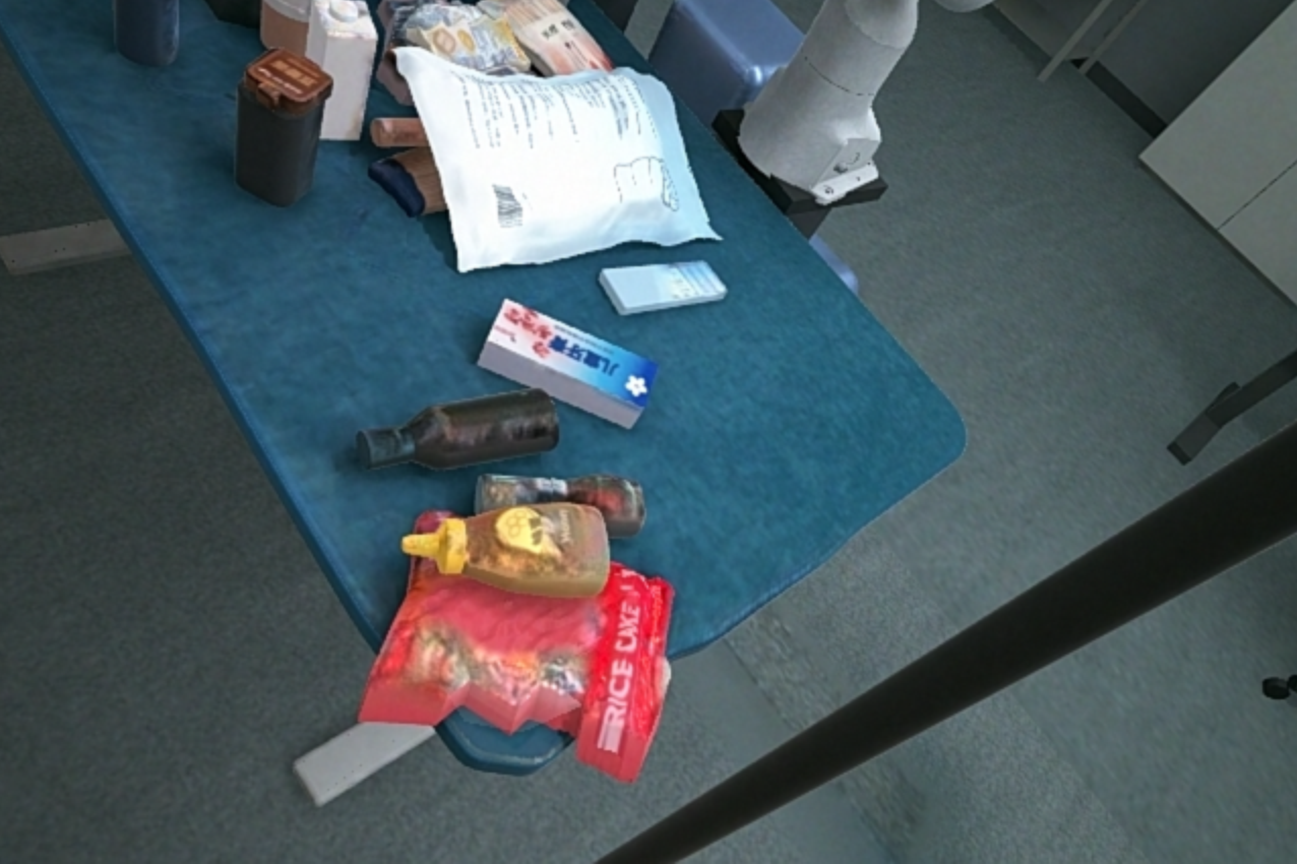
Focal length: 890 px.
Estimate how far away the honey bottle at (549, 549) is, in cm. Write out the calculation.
True span ~ 10.4 cm
Opposite edges: (465, 549), (609, 549)
Span in pixels = 609 - 465 = 144 px
Distance from the camera = focal length * true span / span in pixels = 890 * 10.4 / 144 = 64.3 cm
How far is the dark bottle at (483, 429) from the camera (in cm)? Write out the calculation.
True span ~ 11.6 cm
Opposite edges: (414, 441), (556, 417)
Span in pixels = sqrt((556 - 414)**2 + (441 - 417)**2) = 144 px
Distance from the camera = focal length * true span / span in pixels = 890 * 11.6 / 144 = 71.7 cm
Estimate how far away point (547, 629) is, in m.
0.66
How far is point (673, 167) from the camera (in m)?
1.01
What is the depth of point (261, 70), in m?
0.73
